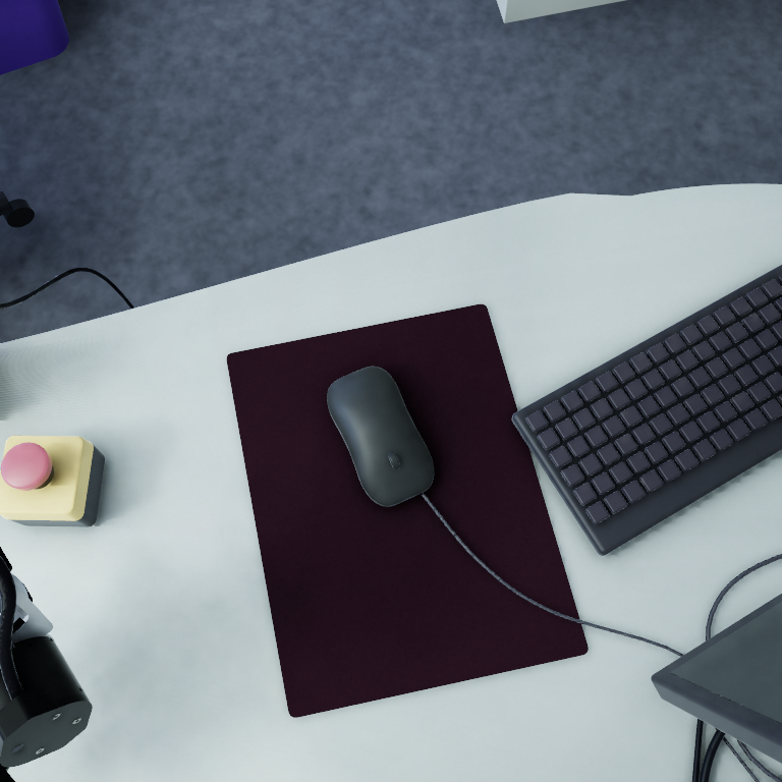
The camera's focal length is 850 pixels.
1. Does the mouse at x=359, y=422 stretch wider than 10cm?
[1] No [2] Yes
1
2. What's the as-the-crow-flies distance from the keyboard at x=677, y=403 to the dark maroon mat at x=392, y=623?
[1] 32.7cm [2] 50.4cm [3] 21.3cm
1
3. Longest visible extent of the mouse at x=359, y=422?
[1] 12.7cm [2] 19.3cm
1
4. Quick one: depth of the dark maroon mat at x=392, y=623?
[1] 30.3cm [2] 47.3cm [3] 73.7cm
3
